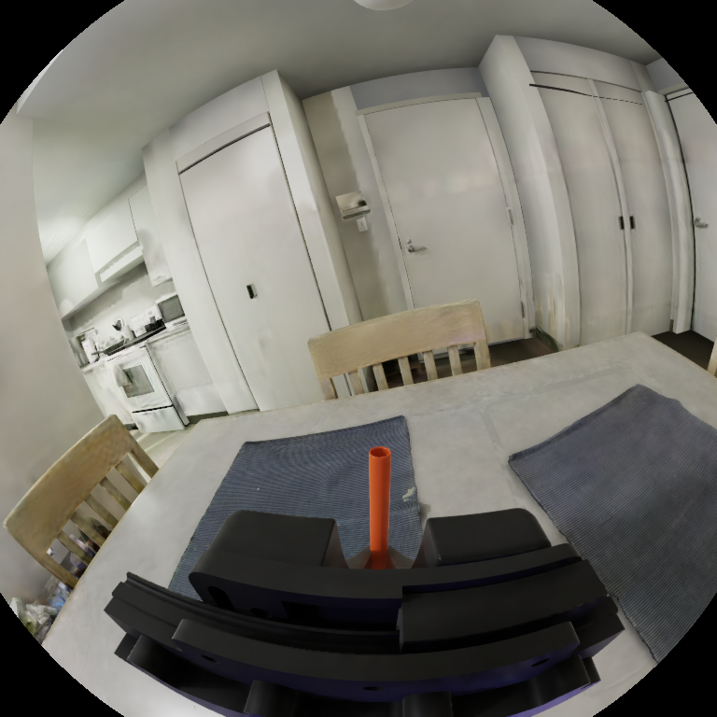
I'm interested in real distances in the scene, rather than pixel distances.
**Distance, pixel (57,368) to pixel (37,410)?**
8.3 in

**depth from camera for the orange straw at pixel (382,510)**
4.3 in

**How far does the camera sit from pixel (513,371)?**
21.5 in

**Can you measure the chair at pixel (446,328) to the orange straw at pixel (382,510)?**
23.7 in

